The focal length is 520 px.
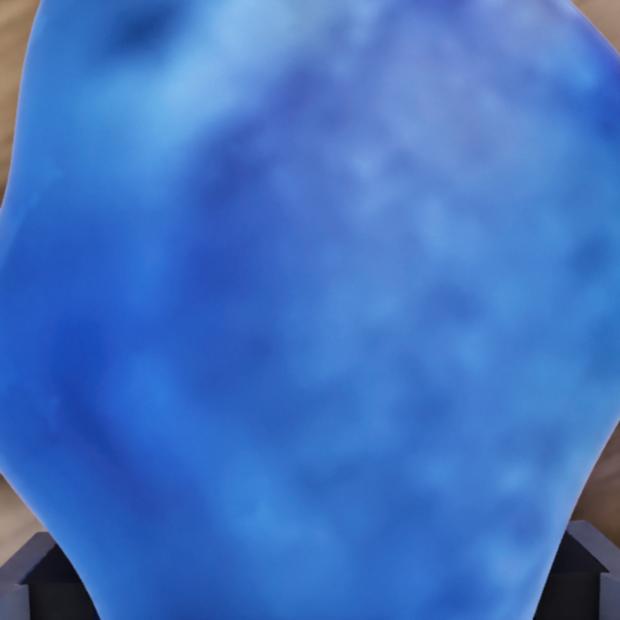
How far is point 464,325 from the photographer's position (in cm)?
5.7

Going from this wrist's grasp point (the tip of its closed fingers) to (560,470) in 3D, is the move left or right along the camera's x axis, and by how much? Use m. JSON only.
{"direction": "right", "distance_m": 0.028}

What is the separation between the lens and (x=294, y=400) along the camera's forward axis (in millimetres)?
56

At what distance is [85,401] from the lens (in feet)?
0.18

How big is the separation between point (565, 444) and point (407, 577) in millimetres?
23

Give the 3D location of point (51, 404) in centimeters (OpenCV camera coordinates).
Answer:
(-2.8, 1.0, 5.7)

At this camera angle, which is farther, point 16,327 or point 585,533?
point 585,533

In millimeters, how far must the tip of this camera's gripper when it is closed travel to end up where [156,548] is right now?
40

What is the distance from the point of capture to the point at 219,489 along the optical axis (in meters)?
0.06

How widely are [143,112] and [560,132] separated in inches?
1.82

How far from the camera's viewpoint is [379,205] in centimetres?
5.7

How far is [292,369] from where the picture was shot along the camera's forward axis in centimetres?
5.6

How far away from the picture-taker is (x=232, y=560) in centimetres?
5.6

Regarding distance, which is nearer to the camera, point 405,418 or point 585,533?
point 405,418

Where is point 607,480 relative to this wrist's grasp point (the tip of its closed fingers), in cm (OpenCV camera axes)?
(5.5, -1.1, 0.9)

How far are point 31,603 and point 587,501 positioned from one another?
93 mm

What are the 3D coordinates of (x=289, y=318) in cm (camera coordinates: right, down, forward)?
(-0.2, 0.1, 5.6)

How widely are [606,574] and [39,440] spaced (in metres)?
0.07

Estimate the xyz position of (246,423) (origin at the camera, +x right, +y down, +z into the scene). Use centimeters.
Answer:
(-0.7, 1.2, 5.6)

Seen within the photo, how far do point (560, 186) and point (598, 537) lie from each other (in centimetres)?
5.4

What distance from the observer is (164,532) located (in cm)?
5.6

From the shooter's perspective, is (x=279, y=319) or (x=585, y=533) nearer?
(x=279, y=319)

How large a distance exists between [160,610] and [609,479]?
0.271ft

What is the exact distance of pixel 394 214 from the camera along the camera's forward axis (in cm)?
5.7
